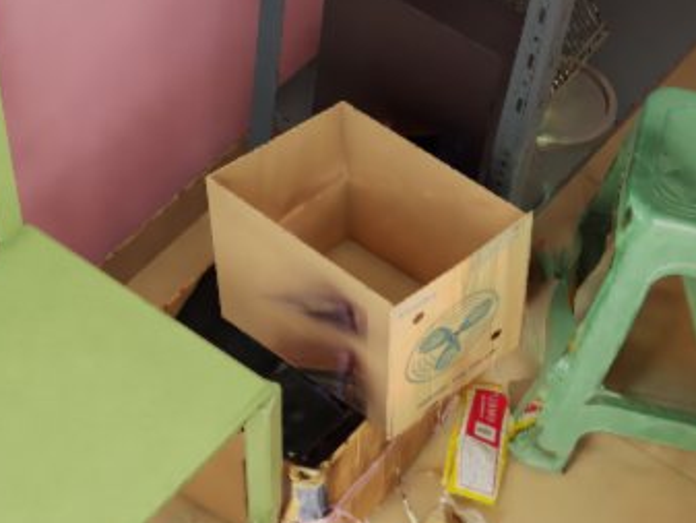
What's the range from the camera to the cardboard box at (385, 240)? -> I'd estimate 2.59 m.
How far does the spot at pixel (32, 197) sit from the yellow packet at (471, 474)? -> Straight line: 0.75 m.
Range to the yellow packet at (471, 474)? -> It's about 2.66 m away.
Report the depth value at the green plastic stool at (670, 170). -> That's 2.45 m.
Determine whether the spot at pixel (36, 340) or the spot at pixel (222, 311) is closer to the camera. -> The spot at pixel (36, 340) is closer.
